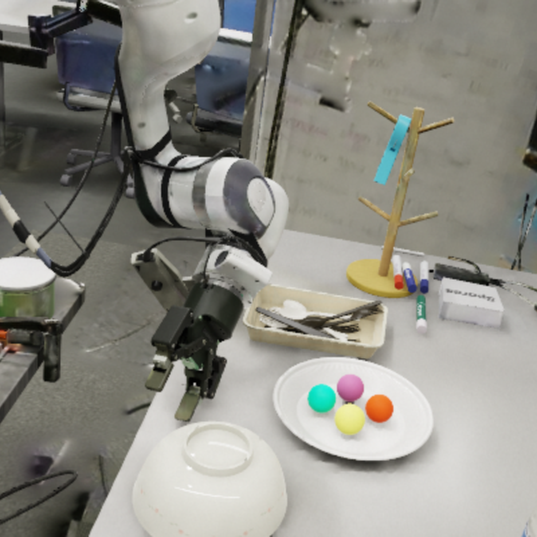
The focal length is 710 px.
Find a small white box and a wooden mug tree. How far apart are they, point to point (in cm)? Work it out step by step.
Small white box: at (470, 298), depth ≈ 131.2 cm
Wooden mug tree: at (380, 282), depth ≈ 136.6 cm
Difference across the image ≈ 16.3 cm
Depth difference = 136.6 - 131.2 = 5.4 cm
Total distance = √(difference across the image² + depth difference²) = √(16.3² + 5.4²) = 17.2 cm
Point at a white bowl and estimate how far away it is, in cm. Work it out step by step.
Pixel: (208, 481)
Edge pixels: (136, 479), (284, 479)
Span in pixels = 284 - 136 = 148 px
Physical span ≈ 16.3 cm
Distance = focal length · physical span / span in pixels = 710 · 16.3 / 148 = 78.2 cm
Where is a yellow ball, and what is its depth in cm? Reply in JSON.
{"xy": [352, 414], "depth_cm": 93.9}
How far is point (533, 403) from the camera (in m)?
1.103
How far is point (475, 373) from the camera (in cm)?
115.3
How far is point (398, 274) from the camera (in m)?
1.371
